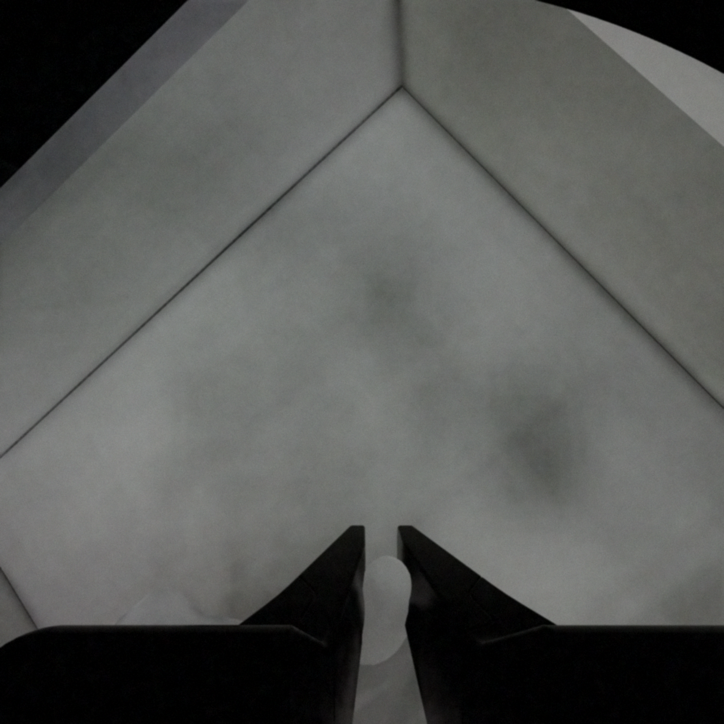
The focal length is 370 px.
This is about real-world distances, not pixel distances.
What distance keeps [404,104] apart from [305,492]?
0.191 metres

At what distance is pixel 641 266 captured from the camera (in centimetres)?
13.2

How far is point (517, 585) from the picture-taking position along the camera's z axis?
0.159 meters

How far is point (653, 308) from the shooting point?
144 millimetres

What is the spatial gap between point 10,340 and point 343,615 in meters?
0.165

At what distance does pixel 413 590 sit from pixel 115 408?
18.0 centimetres

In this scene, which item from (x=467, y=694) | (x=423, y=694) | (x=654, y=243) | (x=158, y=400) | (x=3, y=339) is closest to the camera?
(x=467, y=694)

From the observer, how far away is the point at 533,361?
163 millimetres

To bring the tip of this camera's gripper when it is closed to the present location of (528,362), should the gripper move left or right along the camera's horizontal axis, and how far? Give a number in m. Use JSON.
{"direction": "right", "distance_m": 0.069}

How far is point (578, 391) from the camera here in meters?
0.159

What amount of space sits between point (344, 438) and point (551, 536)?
0.324ft

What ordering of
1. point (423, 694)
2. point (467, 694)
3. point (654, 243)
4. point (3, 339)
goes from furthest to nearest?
point (3, 339) → point (654, 243) → point (423, 694) → point (467, 694)

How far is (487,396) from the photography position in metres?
0.165

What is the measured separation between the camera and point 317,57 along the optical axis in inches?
5.32

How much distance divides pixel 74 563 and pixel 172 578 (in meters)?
0.055

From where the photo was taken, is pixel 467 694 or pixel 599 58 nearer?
pixel 467 694

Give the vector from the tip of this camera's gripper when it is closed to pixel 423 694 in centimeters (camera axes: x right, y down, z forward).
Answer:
(0.8, 1.4, -3.1)

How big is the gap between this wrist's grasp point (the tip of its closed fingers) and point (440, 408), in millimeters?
77

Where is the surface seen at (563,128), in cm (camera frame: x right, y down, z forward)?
(6.4, -7.4, 11.8)

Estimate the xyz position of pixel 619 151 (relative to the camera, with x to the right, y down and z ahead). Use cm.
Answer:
(7.5, -6.1, 10.7)

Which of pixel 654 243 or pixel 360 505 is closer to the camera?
pixel 654 243

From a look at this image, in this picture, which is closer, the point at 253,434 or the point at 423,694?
the point at 423,694

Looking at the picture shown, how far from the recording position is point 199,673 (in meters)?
0.033

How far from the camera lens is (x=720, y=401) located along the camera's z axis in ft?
0.492

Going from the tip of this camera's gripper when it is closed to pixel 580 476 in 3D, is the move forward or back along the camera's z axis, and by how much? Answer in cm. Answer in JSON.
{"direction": "forward", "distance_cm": 5.3}

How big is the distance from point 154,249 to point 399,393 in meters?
0.123

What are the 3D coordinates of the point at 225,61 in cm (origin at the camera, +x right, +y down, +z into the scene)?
(-4.2, -9.3, 11.5)
